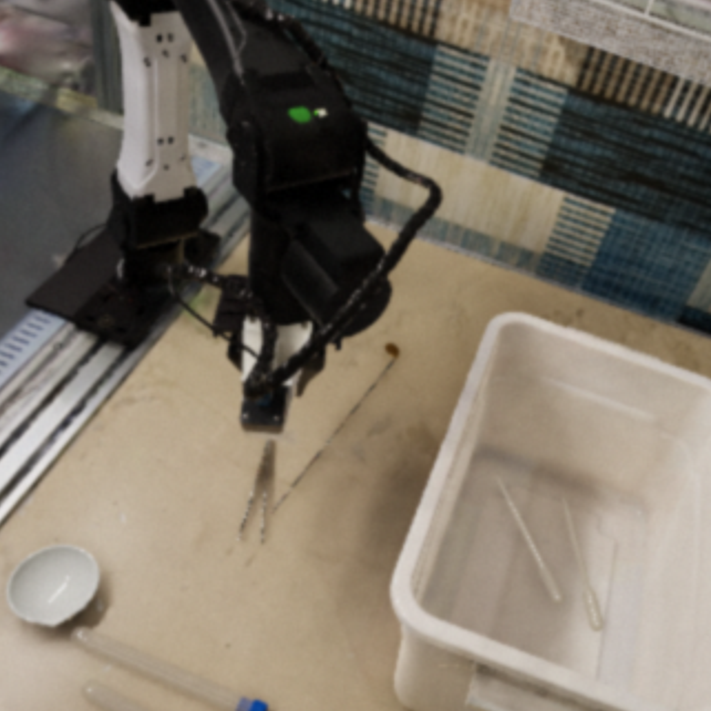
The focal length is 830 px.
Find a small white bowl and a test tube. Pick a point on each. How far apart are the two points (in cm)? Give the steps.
Small white bowl: at (71, 574), depth ≈ 67.2 cm
Test tube: at (204, 687), depth ≈ 62.0 cm
Difference in the image plane ≈ 14.0 cm
Depth difference = 67.2 - 62.0 = 5.2 cm
Distance = √(difference in the image plane² + depth difference²) = √(14.0² + 5.2²) = 14.9 cm
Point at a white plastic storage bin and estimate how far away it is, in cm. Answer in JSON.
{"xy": [565, 386], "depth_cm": 79.1}
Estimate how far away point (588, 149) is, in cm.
105.1
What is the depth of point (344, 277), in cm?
54.2
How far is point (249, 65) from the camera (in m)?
0.558
